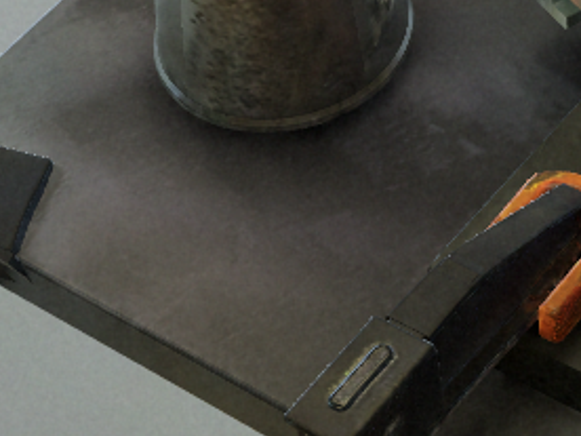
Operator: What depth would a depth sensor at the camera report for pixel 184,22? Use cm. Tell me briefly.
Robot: The camera is 77.9 cm from pixel 184,22.
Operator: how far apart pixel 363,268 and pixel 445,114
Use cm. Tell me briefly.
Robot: ~5.1 cm
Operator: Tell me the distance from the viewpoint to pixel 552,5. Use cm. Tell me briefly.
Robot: Roughly 78.5 cm.
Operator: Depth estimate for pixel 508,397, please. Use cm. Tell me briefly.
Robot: The depth is 73.1 cm.
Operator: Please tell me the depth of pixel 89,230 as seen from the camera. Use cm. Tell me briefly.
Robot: The camera is 77.9 cm from pixel 89,230.
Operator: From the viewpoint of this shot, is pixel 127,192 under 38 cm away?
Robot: no
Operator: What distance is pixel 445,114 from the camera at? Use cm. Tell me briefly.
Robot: Roughly 79.0 cm.
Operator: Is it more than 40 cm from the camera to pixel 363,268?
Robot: yes
